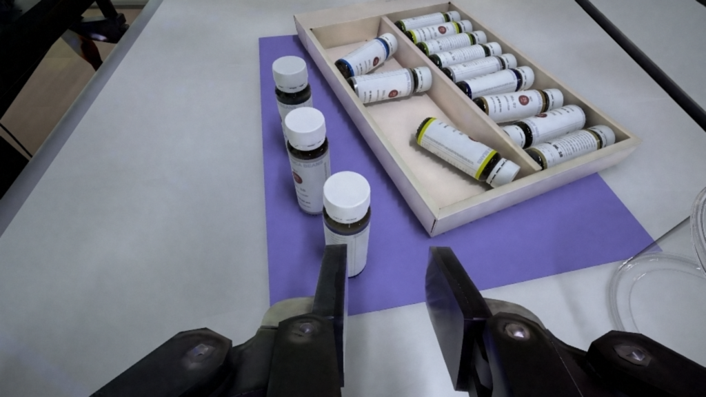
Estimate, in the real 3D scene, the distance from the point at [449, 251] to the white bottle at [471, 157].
About 0.152 m
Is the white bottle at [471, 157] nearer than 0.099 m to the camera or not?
No
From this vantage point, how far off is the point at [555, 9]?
About 0.431 m
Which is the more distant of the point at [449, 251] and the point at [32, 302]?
The point at [32, 302]
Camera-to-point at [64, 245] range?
About 0.217 m
